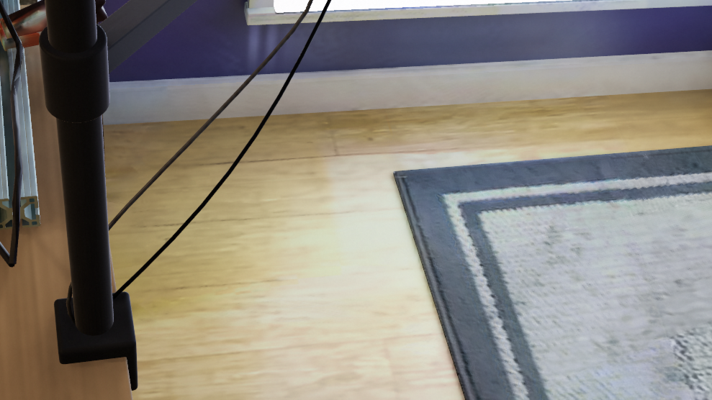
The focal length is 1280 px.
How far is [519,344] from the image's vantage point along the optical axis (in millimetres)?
2038

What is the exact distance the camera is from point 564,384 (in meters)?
1.993

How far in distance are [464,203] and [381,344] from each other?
0.349 metres

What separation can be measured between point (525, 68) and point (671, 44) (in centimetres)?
29.2

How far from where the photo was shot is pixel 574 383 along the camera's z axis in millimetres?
1996

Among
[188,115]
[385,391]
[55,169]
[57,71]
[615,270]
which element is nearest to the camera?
[57,71]

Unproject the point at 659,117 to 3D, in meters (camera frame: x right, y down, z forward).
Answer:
(0.582, -0.158, 2.459)

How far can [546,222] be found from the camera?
222.8 centimetres

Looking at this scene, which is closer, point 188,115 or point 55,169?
point 55,169

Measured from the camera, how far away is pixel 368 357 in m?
1.999

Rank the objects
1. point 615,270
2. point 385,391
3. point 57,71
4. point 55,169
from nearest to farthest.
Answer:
point 57,71 → point 55,169 → point 385,391 → point 615,270

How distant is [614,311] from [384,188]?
45.3cm

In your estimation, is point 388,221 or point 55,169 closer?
point 55,169

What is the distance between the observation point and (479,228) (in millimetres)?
2203

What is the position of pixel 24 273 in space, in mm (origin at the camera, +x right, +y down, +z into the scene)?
(-273, 60, 1056)

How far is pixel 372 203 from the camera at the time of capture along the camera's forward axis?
222.8 cm

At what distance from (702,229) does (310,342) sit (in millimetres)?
745

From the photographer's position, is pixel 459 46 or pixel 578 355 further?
pixel 459 46

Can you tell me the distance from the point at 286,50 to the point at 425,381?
658 millimetres

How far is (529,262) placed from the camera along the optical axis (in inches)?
85.07

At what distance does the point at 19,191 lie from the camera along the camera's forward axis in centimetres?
90.6

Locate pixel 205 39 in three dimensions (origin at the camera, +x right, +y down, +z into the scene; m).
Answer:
(-0.260, -0.278, 2.211)

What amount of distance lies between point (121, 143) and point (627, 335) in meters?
0.933
